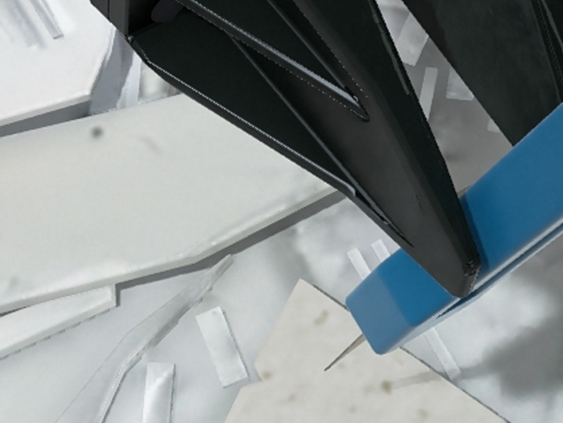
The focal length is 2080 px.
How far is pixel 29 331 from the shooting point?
21.75 inches

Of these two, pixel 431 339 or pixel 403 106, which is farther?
pixel 431 339

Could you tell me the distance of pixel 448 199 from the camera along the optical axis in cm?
35.0

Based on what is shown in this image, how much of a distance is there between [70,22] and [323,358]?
11.9cm

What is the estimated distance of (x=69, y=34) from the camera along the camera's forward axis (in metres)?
0.570

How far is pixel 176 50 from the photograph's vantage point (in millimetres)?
380

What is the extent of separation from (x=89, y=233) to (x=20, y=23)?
0.065 metres

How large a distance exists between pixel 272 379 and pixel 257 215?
0.144ft

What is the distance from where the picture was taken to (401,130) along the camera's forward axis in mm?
344

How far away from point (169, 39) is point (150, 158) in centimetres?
18.0

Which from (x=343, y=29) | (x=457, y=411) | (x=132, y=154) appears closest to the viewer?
(x=343, y=29)

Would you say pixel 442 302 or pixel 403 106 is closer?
pixel 403 106

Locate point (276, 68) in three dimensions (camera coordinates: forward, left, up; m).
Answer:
(0.374, 0.001, 0.026)

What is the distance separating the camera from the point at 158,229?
1.806 feet

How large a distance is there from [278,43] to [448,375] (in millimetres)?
200

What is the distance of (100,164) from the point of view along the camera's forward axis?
1.845 ft

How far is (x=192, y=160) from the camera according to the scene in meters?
0.557

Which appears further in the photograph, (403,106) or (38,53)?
(38,53)

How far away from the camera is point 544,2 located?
354mm

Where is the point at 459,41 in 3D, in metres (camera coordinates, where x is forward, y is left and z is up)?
(0.382, -0.033, 0.031)

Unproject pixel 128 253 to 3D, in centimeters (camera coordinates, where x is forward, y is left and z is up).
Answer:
(54.9, 4.0, -1.1)

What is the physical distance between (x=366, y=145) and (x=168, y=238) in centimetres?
19.6

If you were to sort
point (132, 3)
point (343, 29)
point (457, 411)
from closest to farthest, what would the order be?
point (343, 29) < point (132, 3) < point (457, 411)
